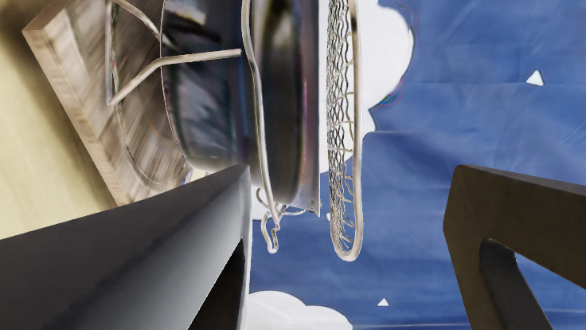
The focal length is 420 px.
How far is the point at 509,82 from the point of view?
536 millimetres

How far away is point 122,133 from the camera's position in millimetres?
277

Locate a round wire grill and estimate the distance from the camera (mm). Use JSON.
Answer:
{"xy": [357, 203], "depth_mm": 226}

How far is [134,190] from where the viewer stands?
0.298m

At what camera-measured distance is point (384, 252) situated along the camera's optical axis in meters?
0.705

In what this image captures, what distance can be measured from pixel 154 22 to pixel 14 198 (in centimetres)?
17.4

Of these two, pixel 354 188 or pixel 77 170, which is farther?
pixel 77 170

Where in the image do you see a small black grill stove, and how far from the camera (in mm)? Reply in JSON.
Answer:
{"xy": [216, 103], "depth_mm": 257}

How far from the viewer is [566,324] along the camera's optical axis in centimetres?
78.3

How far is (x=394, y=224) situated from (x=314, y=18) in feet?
1.708

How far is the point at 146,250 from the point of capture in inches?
1.02

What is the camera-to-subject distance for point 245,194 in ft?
0.220

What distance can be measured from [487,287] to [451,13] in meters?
0.503

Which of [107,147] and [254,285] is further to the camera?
[254,285]

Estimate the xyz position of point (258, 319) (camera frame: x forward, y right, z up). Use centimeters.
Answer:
(78.1, -6.5, -29.0)

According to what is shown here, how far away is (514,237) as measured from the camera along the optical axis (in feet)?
0.183

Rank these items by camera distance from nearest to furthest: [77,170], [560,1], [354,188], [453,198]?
[453,198], [354,188], [77,170], [560,1]

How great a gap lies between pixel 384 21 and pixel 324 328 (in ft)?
1.887

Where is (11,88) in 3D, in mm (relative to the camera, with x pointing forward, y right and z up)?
(216, -147, 40)
